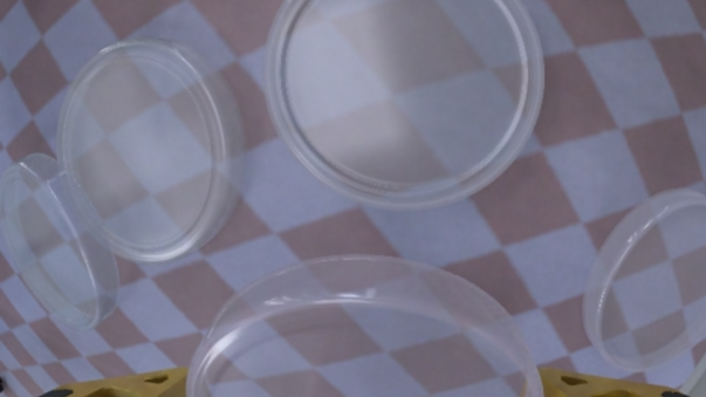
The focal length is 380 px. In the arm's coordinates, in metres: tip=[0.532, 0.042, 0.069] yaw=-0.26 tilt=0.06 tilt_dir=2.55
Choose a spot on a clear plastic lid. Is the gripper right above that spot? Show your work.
Clear plastic lid: pixel (86, 273)
Going straight down, the gripper lands at: (372, 288)
Error right in the picture ≈ -0.111 m
Error up in the picture ≈ 0.013 m
Picture right, in the arm's axes = (cos(yaw), sin(yaw)) = (cos(-0.26), sin(-0.26)) = (0.966, -0.257)
Picture up, in the arm's axes = (-sin(yaw), cos(yaw)) = (0.257, 0.966)
Move = error right * picture right + error up * picture up = -0.111 * (0.966, -0.257) + 0.013 * (0.257, 0.966) = (-0.104, 0.041) m
New position = tip + move = (0.532, 0.042) + (-0.104, 0.041) = (0.428, 0.083) m
Distance to move = sqrt((-0.104)^2 + 0.041^2) = 0.112 m
Lined up (within 0.02 m)? 0.112 >= 0.02, so no
